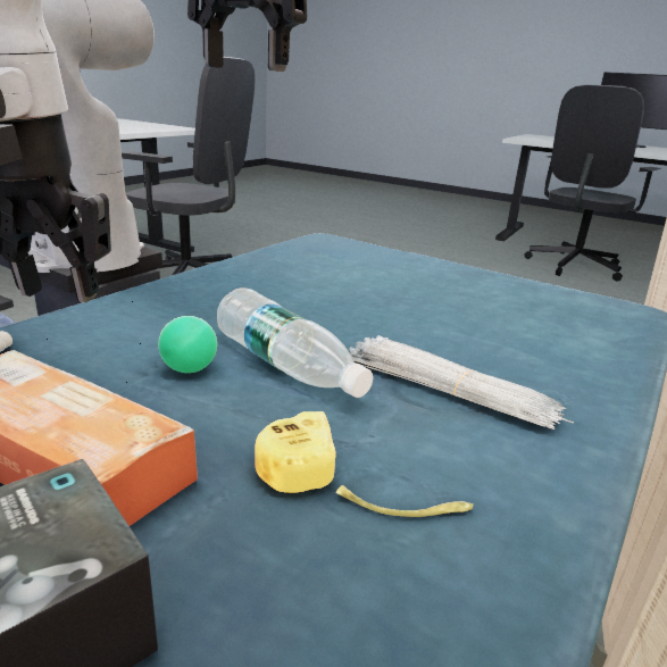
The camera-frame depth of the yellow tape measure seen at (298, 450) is 441 mm.
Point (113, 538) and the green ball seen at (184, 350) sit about 300 mm from each other.
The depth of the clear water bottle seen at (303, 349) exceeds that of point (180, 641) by 246 mm.
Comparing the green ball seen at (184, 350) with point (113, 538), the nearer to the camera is point (113, 538).
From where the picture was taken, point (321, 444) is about 450 mm away.
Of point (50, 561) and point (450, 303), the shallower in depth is point (50, 561).
